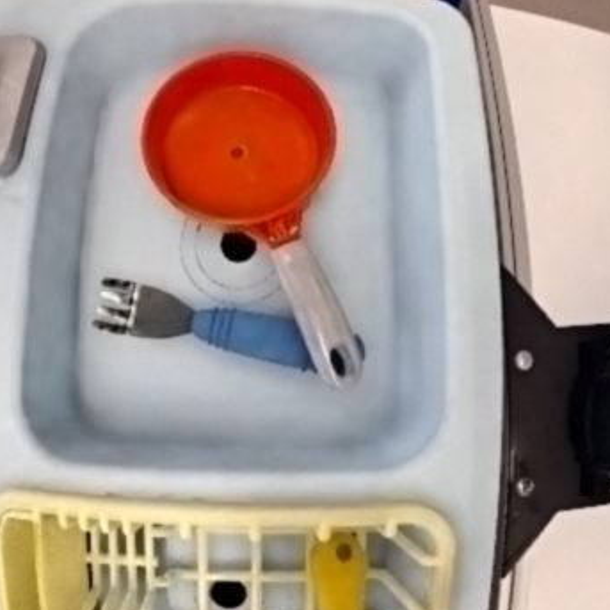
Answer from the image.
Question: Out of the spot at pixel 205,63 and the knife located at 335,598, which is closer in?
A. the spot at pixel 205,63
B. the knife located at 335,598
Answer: B

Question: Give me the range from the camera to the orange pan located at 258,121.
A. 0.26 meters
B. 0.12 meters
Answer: A

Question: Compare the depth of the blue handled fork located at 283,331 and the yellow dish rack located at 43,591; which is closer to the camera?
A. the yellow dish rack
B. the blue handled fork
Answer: A

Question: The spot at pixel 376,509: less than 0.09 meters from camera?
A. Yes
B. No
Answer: B

